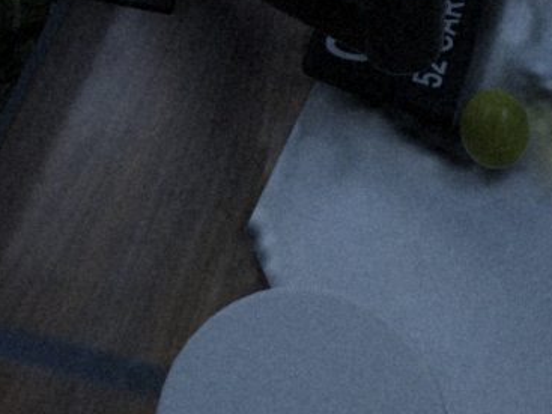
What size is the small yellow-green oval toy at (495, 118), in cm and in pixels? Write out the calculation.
True size ≈ 4.8 cm
Opposite edges: (495, 90), (495, 168)
Size in the image = 168 - 90 = 78 px
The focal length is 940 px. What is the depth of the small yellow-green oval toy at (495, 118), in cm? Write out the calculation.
Depth = focal length * true size / size in the image = 940 * 4.8 / 78 = 57.8 cm
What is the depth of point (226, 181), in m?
0.62
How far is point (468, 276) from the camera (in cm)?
57.1
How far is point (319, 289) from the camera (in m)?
0.36
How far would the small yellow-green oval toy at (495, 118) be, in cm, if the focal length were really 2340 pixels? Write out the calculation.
Depth = focal length * true size / size in the image = 2340 * 4.8 / 78 = 144.0 cm
